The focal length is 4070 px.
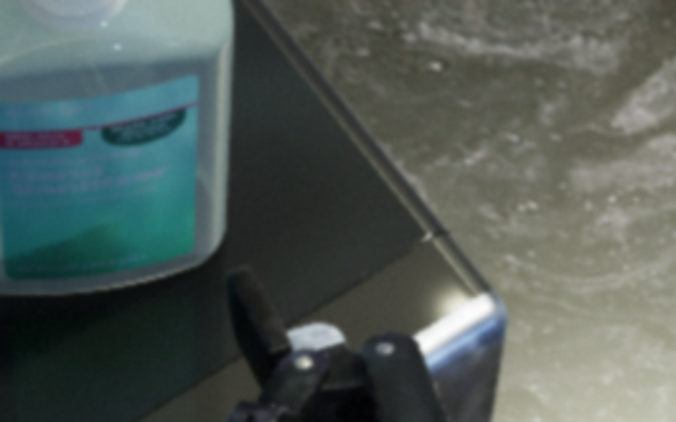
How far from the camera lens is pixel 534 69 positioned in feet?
4.932

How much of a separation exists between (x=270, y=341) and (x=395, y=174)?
0.457ft

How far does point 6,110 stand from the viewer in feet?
3.170

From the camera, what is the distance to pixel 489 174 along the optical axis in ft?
4.864

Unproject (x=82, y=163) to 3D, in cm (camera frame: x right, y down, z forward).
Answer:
(-6.3, -1.2, 99.7)

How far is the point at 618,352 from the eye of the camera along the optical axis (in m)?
1.451

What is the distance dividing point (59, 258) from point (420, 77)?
1.532 ft

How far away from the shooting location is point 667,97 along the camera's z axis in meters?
1.500

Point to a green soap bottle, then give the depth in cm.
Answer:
[100, 204], 102.1 cm

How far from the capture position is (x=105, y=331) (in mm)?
1068

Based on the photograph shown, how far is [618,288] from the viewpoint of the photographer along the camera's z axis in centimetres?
146.3

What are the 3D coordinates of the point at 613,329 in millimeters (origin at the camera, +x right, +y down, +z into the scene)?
(98, 42, 1455)

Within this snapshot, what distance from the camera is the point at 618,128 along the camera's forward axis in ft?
4.899
